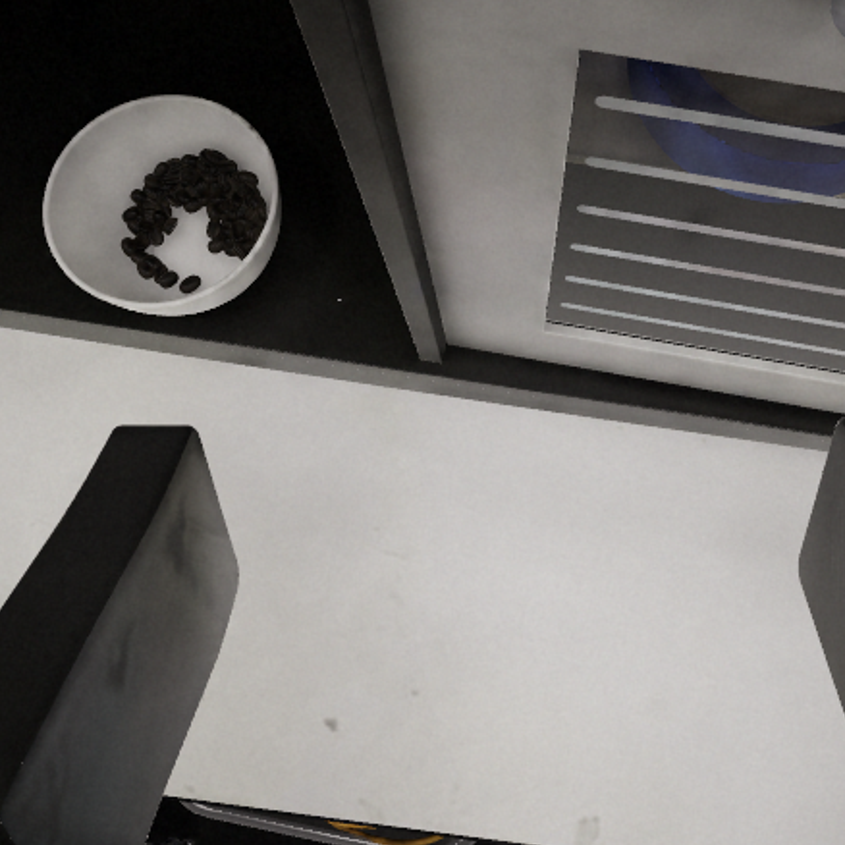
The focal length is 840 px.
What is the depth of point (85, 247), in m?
0.44
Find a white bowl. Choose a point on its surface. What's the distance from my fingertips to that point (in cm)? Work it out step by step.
Where the fingertips would meet: pixel (517, 471), depth ≈ 8.7 cm
White bowl: pixel (93, 259), depth ≈ 43.8 cm
Forward = object depth − fingertip depth = 43.8 − 8.7 = 35.1 cm
Right of the fingertips ≈ -22.3 cm
Down from the fingertips ≈ -8.0 cm
Distance = √(forward² + right² + down²) = √(35.1² + (-22.3)² + (-8.0)²) = 42.3 cm
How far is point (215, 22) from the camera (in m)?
0.50
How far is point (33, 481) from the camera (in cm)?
51.1
